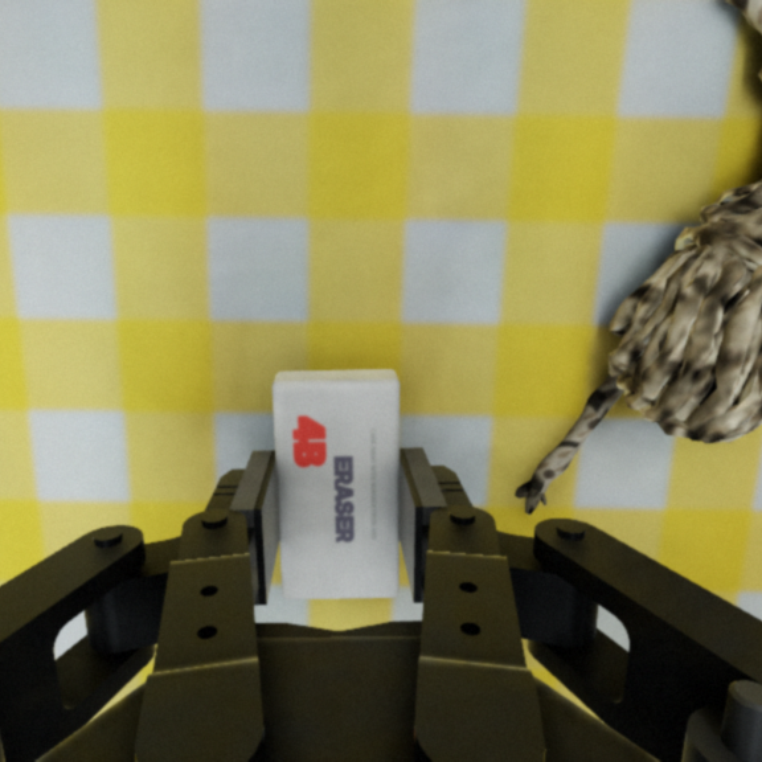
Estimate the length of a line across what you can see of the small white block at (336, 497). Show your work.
Actual span ≈ 6.0 cm
Edge pixels: (336, 370), (336, 599)
Apparent span = 599 − 370 = 229 px
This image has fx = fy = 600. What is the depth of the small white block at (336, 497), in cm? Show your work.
Distance from the camera = focal length × actual span ÷ apparent span = 600 × 6.0 ÷ 229 = 15.7 cm
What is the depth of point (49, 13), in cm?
15.2
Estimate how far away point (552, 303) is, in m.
0.169
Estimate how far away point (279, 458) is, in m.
0.147
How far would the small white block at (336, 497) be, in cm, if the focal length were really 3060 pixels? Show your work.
Distance from the camera = focal length × actual span ÷ apparent span = 3060 × 6.0 ÷ 229 = 80.2 cm
